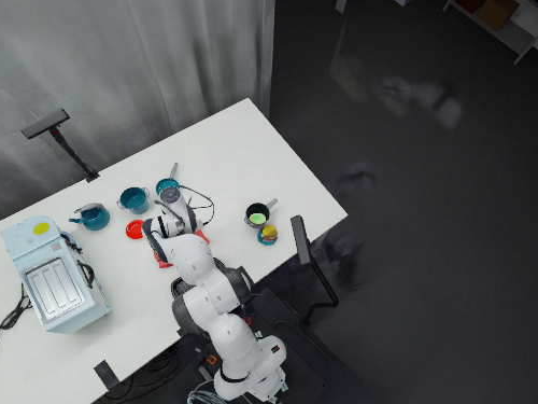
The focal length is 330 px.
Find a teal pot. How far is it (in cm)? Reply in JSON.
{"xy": [139, 197], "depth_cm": 163.7}
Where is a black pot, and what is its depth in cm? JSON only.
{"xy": [254, 209], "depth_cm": 169.5}
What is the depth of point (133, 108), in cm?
161.1
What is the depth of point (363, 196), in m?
2.751
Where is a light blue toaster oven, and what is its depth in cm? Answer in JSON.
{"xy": [44, 236], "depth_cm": 130.6}
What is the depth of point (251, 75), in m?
2.018
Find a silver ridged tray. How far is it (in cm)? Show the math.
Pixel: (53, 272)
Edge pixels: (39, 262), (64, 314)
Span in pixels = sqrt((64 - 39)^2 + (314 - 262)^2) = 58 px
Real span ≈ 22.9 cm
Depth = focal length * real span / span in pixels = 330 * 22.9 / 58 = 130.3 cm
